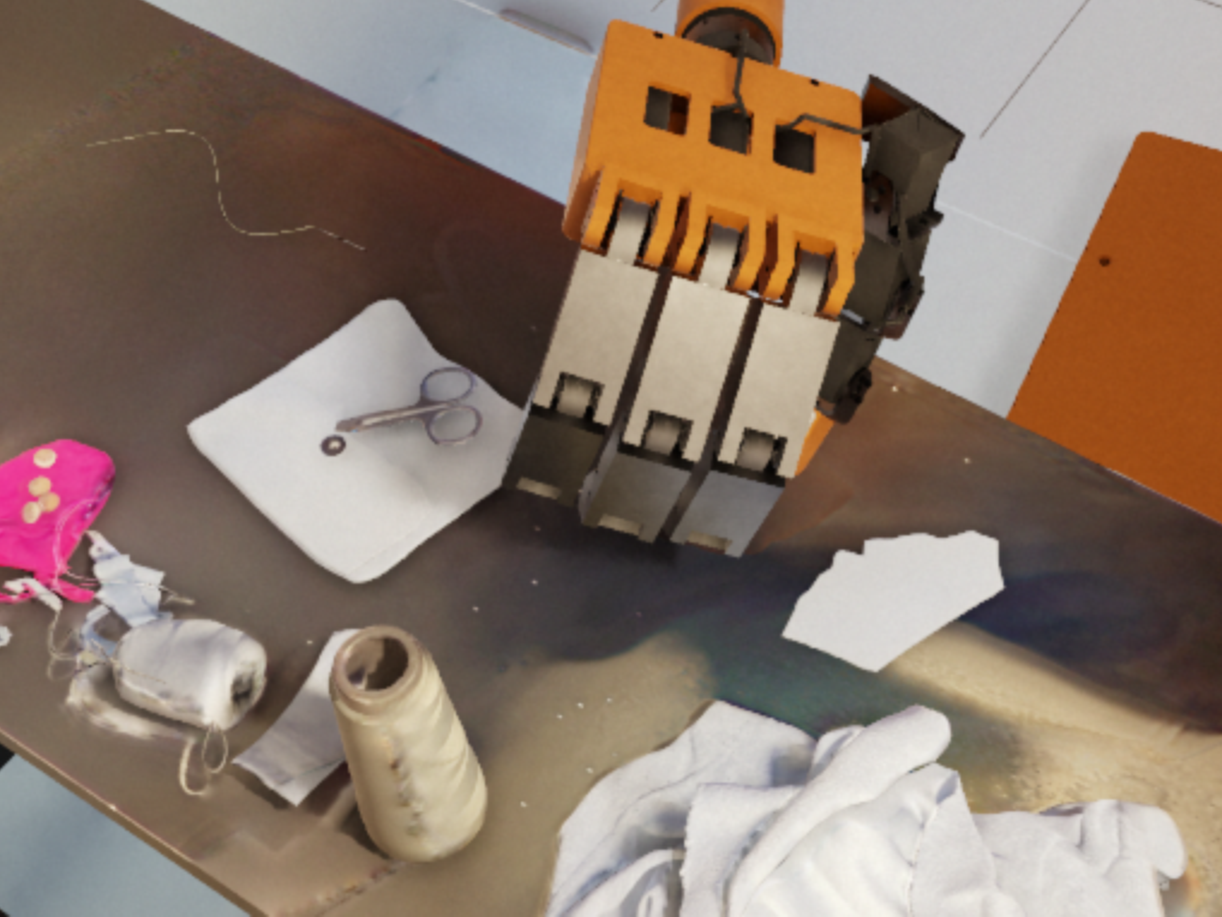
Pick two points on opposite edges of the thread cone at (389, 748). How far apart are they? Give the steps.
Physical span ≈ 4.7 cm
Endpoints: (348, 762), (460, 725)
Span in the image = sqrt((460 - 348)^2 + (762 - 725)^2) = 118 px
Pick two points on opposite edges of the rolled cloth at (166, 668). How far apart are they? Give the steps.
Physical span ≈ 4.2 cm
Endpoints: (151, 712), (184, 619)
Span in the image = sqrt((184 - 151)^2 + (712 - 619)^2) = 99 px
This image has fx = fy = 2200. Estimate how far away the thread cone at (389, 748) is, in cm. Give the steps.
Distance = focal length * physical span / span in the image = 2200 * 4.7 / 118 = 87.6 cm
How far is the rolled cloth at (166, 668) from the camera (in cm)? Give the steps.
Distance = focal length * physical span / span in the image = 2200 * 4.2 / 99 = 93.3 cm
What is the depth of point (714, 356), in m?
0.854
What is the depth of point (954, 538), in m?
1.015
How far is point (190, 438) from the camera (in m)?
1.076
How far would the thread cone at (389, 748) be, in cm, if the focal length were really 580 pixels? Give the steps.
Distance = focal length * physical span / span in the image = 580 * 4.7 / 118 = 23.1 cm
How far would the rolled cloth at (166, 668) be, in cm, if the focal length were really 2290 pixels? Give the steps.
Distance = focal length * physical span / span in the image = 2290 * 4.2 / 99 = 97.2 cm
